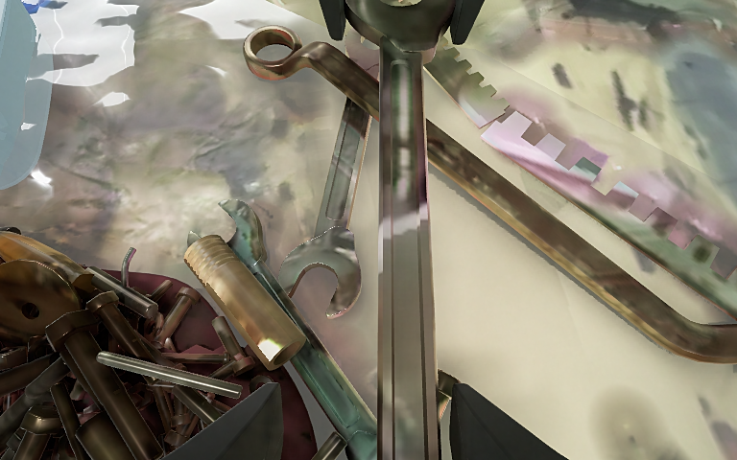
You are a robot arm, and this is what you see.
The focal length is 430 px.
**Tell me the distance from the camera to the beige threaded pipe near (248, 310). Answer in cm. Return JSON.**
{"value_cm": 15.0}

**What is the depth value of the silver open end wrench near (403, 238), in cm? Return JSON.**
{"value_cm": 9.7}

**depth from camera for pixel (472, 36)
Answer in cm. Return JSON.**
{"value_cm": 23.4}

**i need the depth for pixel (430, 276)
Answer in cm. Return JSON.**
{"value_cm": 9.3}

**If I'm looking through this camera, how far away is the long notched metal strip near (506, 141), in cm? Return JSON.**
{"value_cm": 20.5}

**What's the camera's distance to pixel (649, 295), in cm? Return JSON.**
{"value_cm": 17.0}

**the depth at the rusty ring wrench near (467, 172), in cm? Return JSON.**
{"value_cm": 18.2}

